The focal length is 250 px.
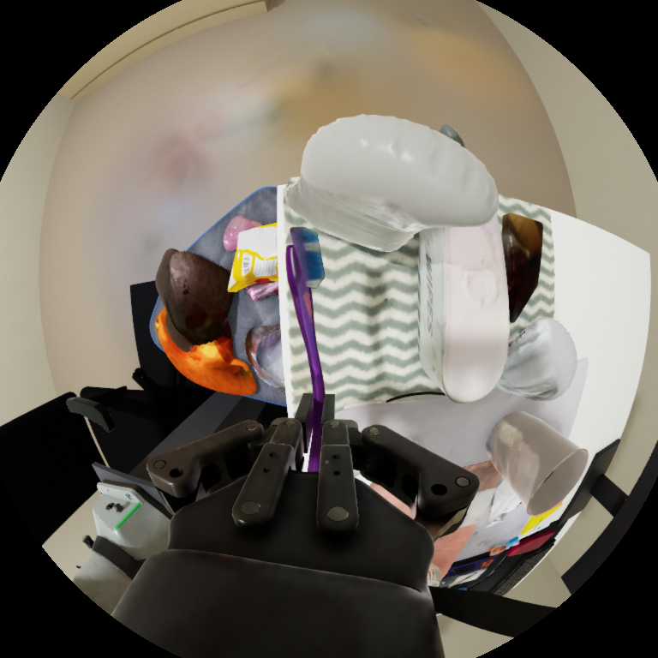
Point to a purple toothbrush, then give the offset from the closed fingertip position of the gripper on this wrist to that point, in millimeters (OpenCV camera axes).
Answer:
(303, 274), offset (-8, -82, -24)

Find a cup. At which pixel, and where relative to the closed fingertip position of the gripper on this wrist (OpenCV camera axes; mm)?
(535, 471), offset (203, 85, -8)

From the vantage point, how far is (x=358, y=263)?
0.222m

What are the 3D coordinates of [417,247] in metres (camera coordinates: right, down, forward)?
(0.084, -0.078, 0.218)

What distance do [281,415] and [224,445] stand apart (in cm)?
103.2

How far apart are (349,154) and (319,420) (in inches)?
5.83

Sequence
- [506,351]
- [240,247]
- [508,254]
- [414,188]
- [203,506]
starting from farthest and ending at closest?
1. [240,247]
2. [508,254]
3. [506,351]
4. [414,188]
5. [203,506]

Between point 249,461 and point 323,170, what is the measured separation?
0.151 m

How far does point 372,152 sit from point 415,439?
0.889 feet

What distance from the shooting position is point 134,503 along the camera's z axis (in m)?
0.257

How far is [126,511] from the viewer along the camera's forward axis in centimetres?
23.4

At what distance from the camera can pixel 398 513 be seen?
6.1cm

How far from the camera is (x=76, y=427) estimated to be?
0.571 meters

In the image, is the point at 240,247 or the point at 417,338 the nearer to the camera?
the point at 417,338

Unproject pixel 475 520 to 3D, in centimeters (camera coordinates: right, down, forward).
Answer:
(24.4, 31.8, 27.4)

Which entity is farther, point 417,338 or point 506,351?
point 417,338

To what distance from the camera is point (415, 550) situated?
0.150ft

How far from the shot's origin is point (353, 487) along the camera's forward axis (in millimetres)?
67

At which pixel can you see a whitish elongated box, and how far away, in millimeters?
(476, 262), 159 millimeters

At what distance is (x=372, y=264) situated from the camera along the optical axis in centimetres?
22.2
